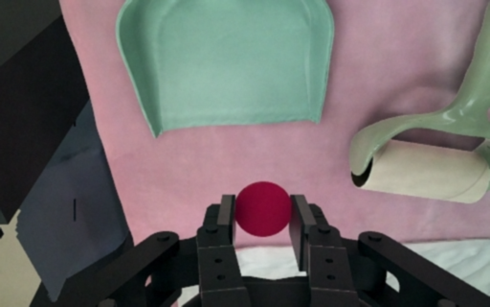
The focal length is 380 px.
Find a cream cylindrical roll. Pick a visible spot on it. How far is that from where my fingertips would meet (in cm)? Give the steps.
Where the fingertips would meet: at (263, 217), depth ≈ 18.8 cm
Cream cylindrical roll: at (449, 176), depth ≈ 29.7 cm
Ahead = object depth - fingertip depth = 29.7 - 18.8 = 10.9 cm
Right of the fingertips ≈ 15.3 cm
Down from the fingertips ≈ -1.4 cm
Straight-line distance = sqrt(ahead^2 + right^2 + down^2) = sqrt(10.9^2 + 15.3^2 + (-1.4)^2) = 18.8 cm
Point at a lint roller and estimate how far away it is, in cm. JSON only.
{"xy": [473, 113], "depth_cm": 26.0}
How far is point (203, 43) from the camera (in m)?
0.270
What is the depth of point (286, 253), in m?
0.412
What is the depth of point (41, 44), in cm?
45.1
